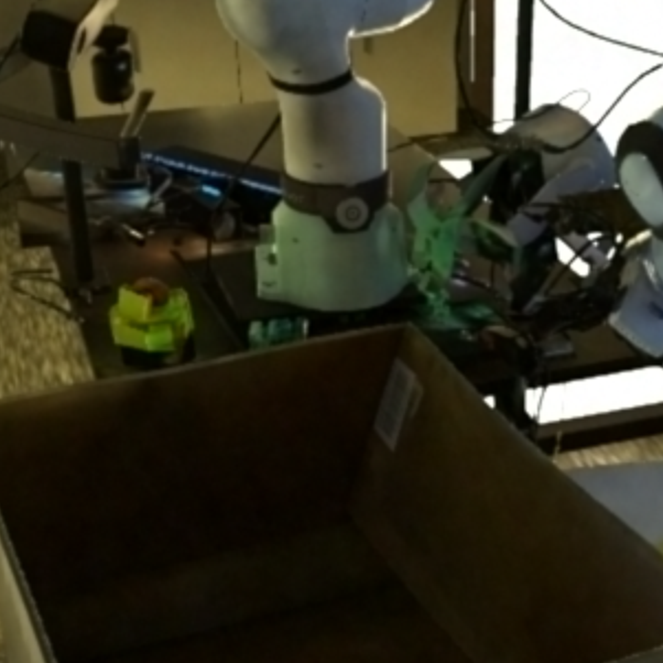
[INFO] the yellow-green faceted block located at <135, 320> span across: 0.08 meters.
